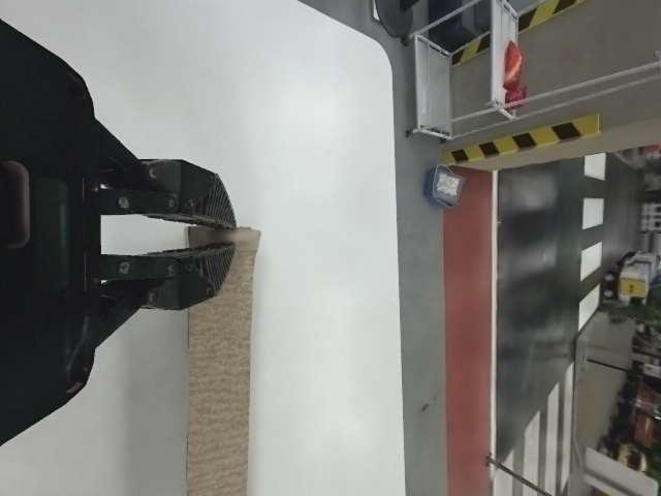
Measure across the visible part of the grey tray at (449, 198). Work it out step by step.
True size ≈ 20.0 cm
Opposite edges: (443, 202), (451, 173)
Size in the image = sqrt((451 - 443)^2 + (202 - 173)^2) = 30 px
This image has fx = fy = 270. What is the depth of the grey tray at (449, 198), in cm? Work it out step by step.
Depth = focal length * true size / size in the image = 270 * 20.0 / 30 = 180.0 cm
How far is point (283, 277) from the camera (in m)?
0.310
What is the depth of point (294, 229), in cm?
31.6
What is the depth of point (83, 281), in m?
0.066
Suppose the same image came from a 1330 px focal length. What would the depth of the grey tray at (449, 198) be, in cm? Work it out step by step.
Depth = focal length * true size / size in the image = 1330 * 20.0 / 30 = 886.7 cm
